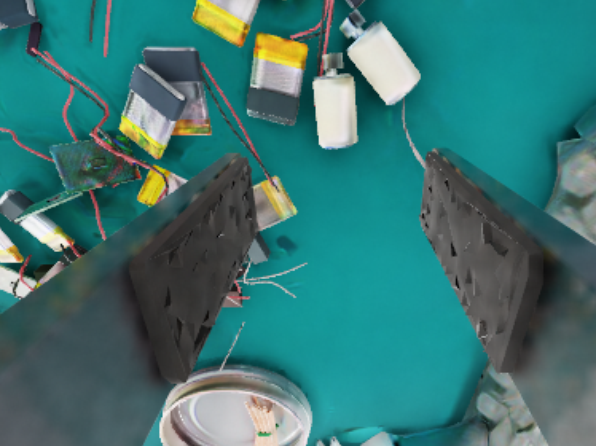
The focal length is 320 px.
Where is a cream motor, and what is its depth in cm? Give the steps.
Position in the image: (343, 97)
Edges: (332, 54), (337, 148)
Span in pixels = √((337 − 332)² + (148 − 54)²) = 94 px
Physical span ≈ 3.3 cm
Depth = focal length × physical span ÷ span in pixels = 320 × 3.3 ÷ 94 = 11.2 cm
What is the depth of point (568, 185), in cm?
14.4
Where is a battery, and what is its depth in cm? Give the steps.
Position in the image: (282, 104)
Edges: (251, 75), (301, 82)
Span in pixels = √((301 − 251)² + (82 − 75)²) = 50 px
Physical span ≈ 1.9 cm
Depth = focal length × physical span ÷ span in pixels = 320 × 1.9 ÷ 50 = 12.2 cm
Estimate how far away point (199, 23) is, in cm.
11.6
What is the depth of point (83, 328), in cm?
3.3
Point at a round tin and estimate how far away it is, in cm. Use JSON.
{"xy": [247, 434], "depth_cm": 21.7}
